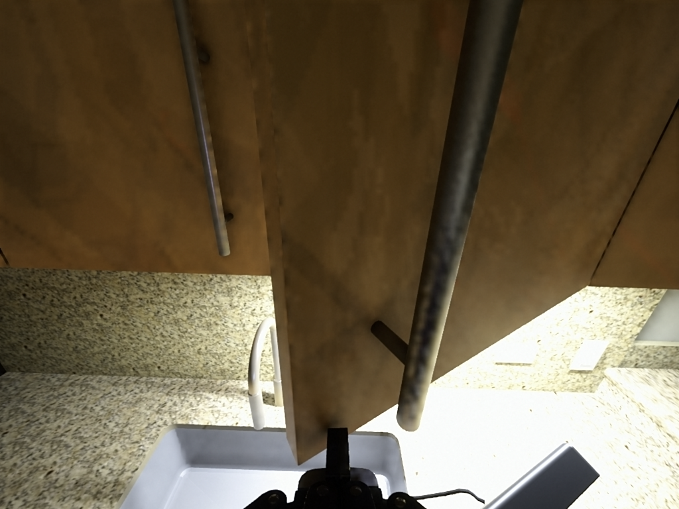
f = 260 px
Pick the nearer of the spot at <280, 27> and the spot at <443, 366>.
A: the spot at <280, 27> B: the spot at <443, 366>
A
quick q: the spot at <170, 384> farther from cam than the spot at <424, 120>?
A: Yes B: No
A
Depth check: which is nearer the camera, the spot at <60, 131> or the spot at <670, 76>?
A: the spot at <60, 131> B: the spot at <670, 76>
B
